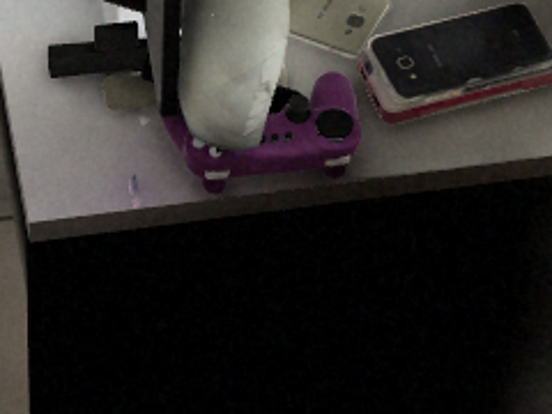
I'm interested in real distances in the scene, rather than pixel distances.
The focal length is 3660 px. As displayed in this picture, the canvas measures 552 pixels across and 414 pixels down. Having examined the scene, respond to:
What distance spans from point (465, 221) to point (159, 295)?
0.262m

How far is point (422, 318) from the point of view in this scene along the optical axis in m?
3.143

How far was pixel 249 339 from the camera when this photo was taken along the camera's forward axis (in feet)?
10.239

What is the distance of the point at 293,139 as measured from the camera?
9.662 feet

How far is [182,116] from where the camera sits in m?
2.958

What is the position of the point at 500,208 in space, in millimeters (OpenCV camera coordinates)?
(186, 1, 3045)

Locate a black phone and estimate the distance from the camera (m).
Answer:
[456,47], 3.027 m

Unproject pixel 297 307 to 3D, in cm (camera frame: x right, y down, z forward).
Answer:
(1.8, 8.5, 309.9)

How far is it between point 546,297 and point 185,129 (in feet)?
1.287

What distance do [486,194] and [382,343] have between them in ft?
0.662

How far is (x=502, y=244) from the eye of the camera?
10.119ft

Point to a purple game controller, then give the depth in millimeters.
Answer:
[284, 143], 2941 millimeters

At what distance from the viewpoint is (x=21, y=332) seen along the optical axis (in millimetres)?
3879

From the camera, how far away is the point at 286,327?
10.229 feet

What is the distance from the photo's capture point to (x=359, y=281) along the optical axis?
10.129 ft
